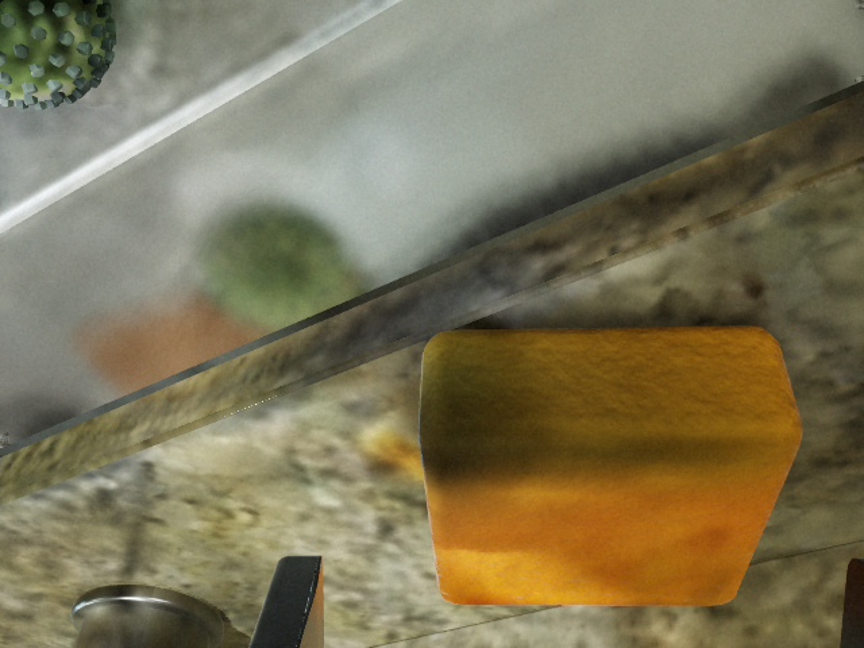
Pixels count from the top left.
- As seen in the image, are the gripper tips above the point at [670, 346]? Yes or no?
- no
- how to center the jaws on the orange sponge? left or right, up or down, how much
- right by 2.2 centimetres and up by 1.1 centimetres
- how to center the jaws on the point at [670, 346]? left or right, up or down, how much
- right by 2.1 centimetres and up by 3.8 centimetres
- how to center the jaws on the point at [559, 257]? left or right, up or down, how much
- left by 0.0 centimetres and up by 5.5 centimetres
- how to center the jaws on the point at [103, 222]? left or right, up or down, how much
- left by 14.1 centimetres and up by 5.1 centimetres
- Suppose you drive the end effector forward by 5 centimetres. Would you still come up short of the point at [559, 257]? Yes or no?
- no
